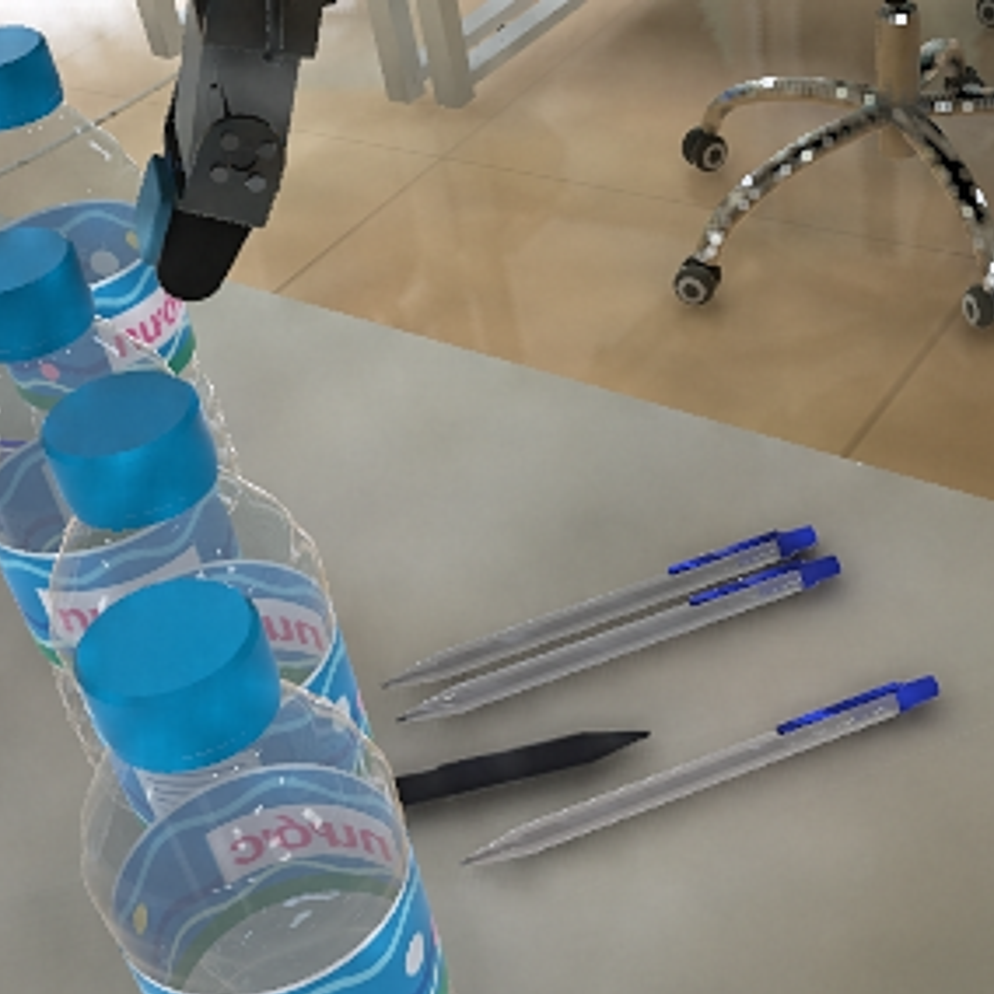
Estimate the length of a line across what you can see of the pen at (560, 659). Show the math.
True size ~ 14.0 cm
Endpoints: (396, 719), (839, 560)
Size in the image = sqrt((839 - 396)**2 + (719 - 560)**2) = 471 px
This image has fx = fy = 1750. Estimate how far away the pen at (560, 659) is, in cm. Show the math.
Distance = focal length * true size / size in the image = 1750 * 14.0 / 471 = 52.0 cm
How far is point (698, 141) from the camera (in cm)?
225.5
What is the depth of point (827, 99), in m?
2.100
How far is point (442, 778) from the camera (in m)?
0.474
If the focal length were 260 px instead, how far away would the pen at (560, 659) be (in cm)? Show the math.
Distance = focal length * true size / size in the image = 260 * 14.0 / 471 = 7.7 cm
